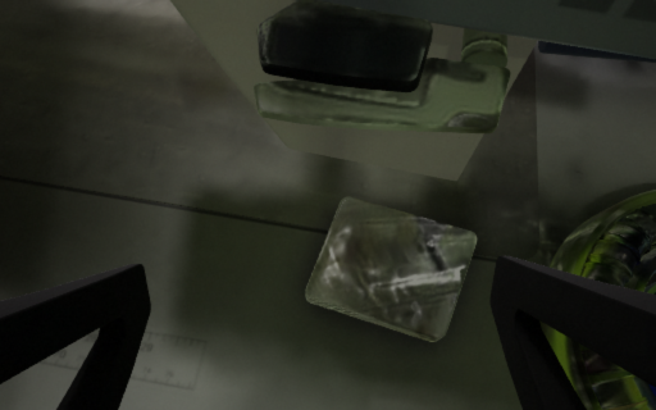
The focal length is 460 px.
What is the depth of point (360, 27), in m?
0.129
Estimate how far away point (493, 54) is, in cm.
13.3
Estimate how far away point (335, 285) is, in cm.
20.7
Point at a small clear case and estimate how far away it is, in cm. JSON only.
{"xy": [405, 286], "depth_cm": 20.6}
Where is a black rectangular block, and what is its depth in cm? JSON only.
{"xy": [399, 90], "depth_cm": 12.4}
